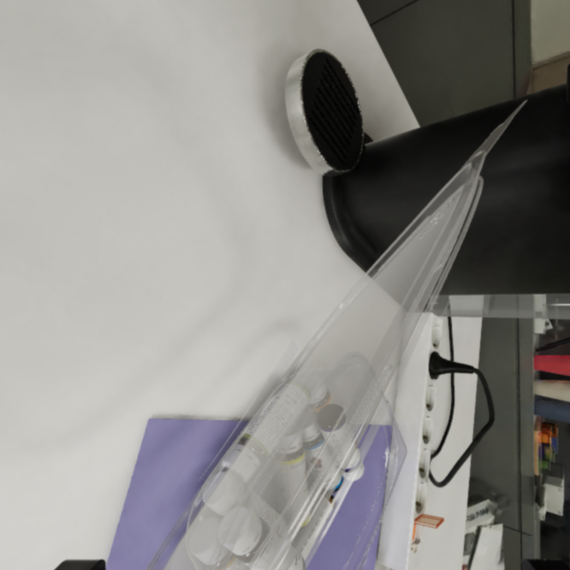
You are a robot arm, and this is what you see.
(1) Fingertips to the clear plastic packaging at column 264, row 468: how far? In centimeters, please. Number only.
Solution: 2.5
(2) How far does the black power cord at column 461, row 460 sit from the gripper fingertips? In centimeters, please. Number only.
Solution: 34.2
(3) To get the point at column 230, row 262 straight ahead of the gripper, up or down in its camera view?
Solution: up
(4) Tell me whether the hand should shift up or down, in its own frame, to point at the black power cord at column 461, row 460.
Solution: down
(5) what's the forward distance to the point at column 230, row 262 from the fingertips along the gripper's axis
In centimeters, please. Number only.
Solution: 15.6
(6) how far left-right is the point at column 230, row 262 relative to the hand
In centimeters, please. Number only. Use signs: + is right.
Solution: -6.8
